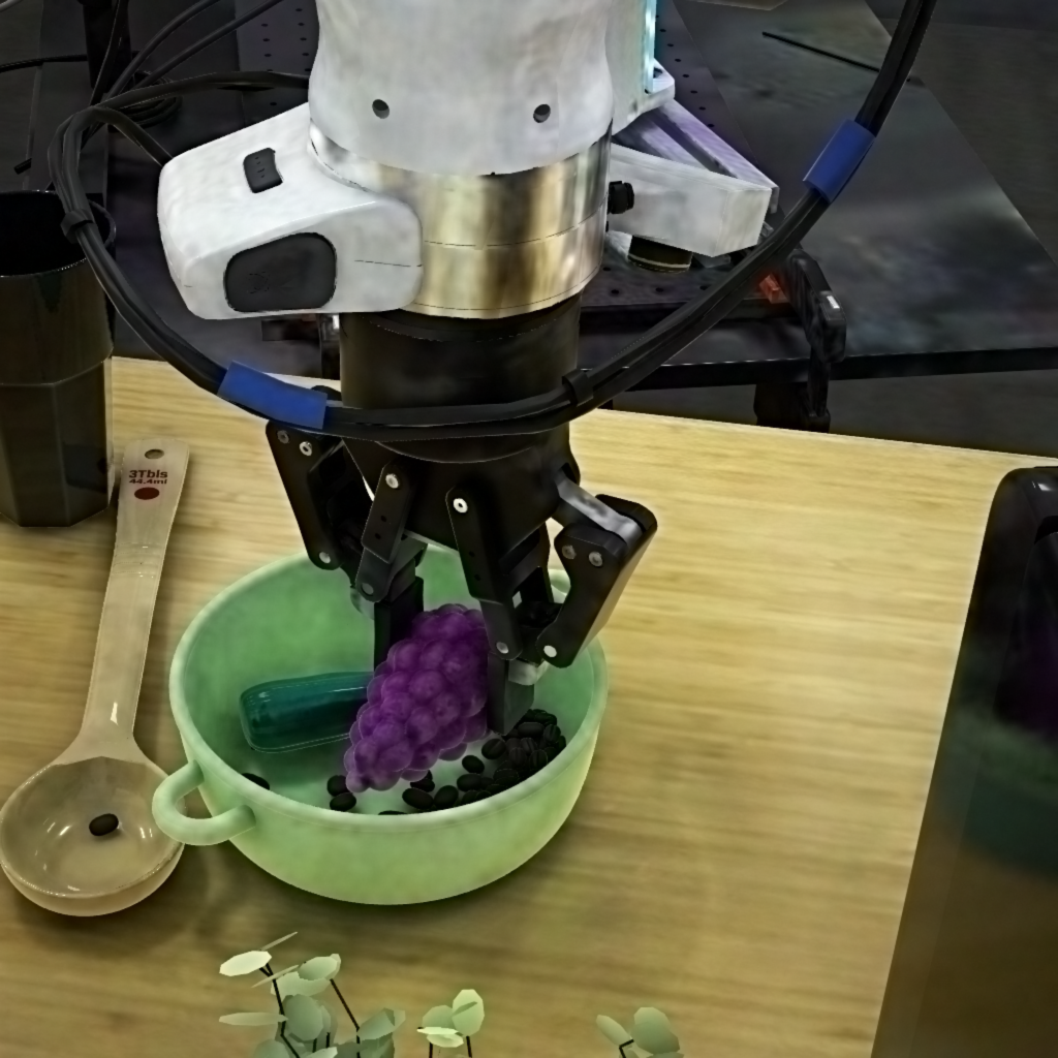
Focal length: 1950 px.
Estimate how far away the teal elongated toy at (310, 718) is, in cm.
72.4
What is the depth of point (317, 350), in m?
1.039
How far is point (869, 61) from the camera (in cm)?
136.7
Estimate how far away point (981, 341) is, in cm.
107.4
